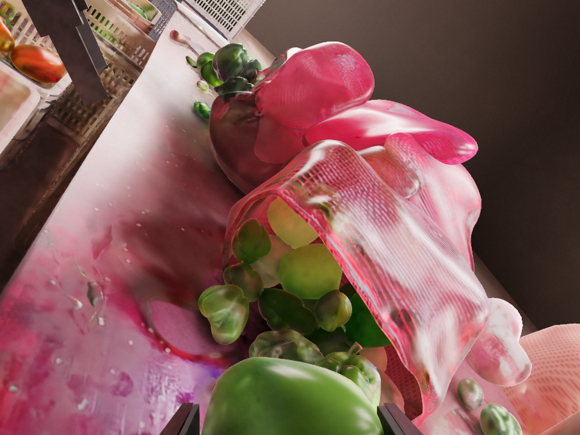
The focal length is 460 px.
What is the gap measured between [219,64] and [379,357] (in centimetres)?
65.8

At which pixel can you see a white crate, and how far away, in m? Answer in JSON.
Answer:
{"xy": [4, 119], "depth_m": 0.731}

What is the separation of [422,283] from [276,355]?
17.6cm

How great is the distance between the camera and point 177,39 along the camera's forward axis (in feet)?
4.383

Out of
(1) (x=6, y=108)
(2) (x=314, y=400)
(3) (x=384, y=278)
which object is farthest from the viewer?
(1) (x=6, y=108)

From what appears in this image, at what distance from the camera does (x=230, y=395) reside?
0.503ft

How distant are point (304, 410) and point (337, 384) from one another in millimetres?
17

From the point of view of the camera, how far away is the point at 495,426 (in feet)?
2.858

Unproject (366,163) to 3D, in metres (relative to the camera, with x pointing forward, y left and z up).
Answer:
(0.531, -0.088, 0.062)

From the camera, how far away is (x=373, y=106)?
2.513 ft

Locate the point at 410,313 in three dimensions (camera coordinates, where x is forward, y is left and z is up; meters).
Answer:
(0.490, -0.126, -0.101)

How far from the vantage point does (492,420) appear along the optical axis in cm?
88.0

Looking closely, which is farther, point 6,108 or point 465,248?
point 6,108

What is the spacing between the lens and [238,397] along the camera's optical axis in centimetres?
15.1

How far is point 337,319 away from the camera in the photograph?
55.5 cm

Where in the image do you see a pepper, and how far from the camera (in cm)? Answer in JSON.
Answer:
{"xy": [233, 316], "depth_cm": 48.0}

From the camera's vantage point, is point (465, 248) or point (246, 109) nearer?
point (465, 248)

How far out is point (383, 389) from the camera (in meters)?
0.552

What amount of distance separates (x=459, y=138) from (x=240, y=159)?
36.6 cm
